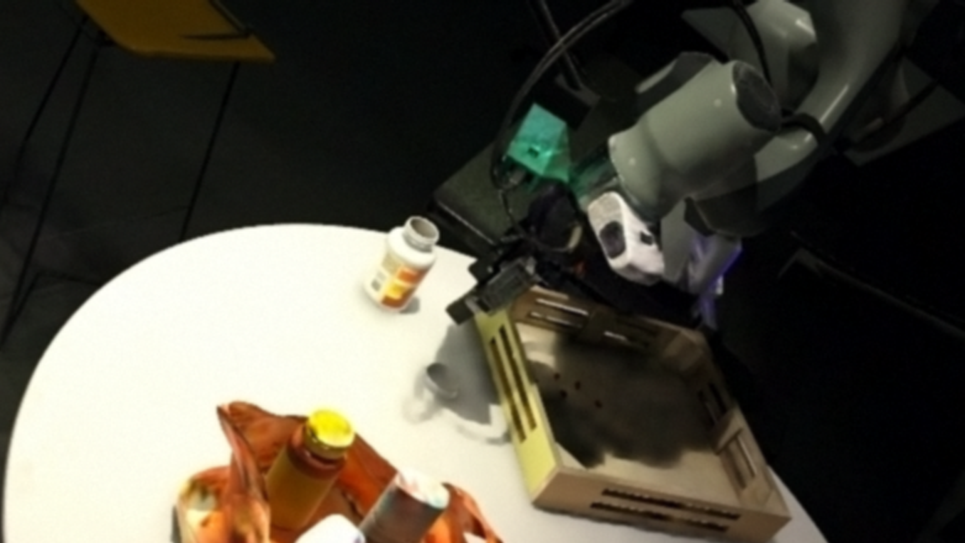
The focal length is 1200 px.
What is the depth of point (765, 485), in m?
1.291
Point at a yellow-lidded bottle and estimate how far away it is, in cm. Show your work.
Position in the image: (293, 496)
Opposite edges: (272, 466), (323, 497)
Apparent size = √((323 - 272)² + (497 - 466)²) = 60 px
Actual size ≈ 4.8 cm
Distance from the camera = focal length × actual size / apparent size = 1200 × 4.8 / 60 = 96.0 cm
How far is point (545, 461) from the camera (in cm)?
114.9
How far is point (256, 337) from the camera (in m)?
1.142
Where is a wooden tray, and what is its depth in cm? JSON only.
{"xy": [594, 456], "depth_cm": 125.6}
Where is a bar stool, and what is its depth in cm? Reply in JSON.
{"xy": [168, 22], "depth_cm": 225.5}
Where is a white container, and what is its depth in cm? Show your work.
Position in the image: (409, 253)
Opposite edges: (377, 305), (428, 220)
Apparent size = √((428 - 377)² + (305 - 220)²) = 99 px
Actual size ≈ 10.4 cm
Distance from the camera = focal length × actual size / apparent size = 1200 × 10.4 / 99 = 126.1 cm
